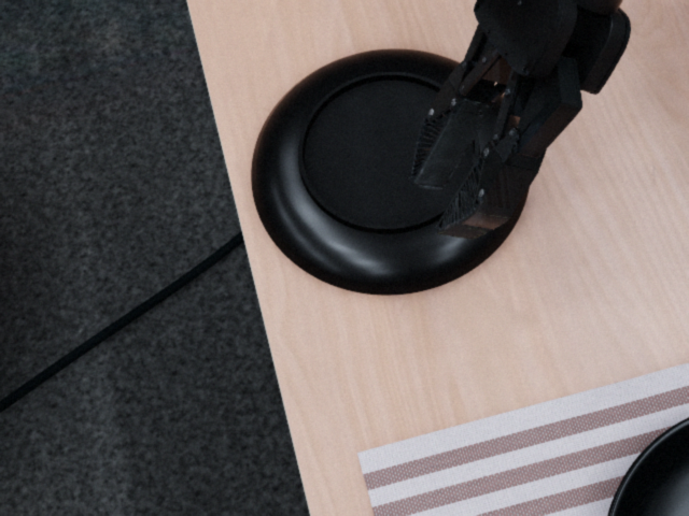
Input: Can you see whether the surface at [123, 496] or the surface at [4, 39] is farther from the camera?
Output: the surface at [4, 39]
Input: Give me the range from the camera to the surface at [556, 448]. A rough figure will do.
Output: 0.7 m
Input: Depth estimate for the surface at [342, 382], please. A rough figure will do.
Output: 0.7 m
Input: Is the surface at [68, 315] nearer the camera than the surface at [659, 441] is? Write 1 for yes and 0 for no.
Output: 0
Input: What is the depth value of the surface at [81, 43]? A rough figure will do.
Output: 1.6 m
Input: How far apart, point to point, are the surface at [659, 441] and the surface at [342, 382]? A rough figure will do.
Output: 0.2 m
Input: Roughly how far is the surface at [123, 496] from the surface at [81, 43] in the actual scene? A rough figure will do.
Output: 0.7 m
